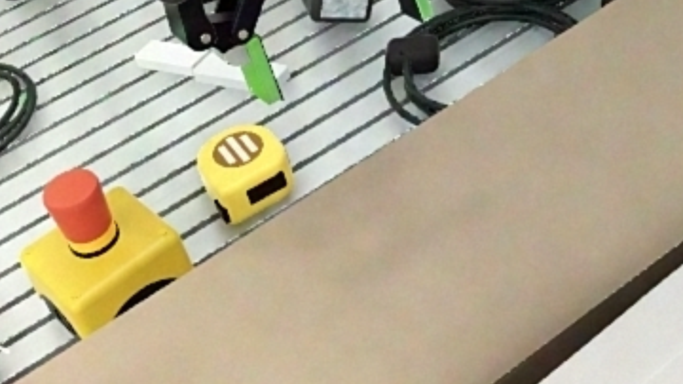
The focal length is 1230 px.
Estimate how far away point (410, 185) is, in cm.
63.5
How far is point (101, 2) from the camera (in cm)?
105.7
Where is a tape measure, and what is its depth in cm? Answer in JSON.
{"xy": [241, 153], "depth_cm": 82.7}
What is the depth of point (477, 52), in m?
0.927
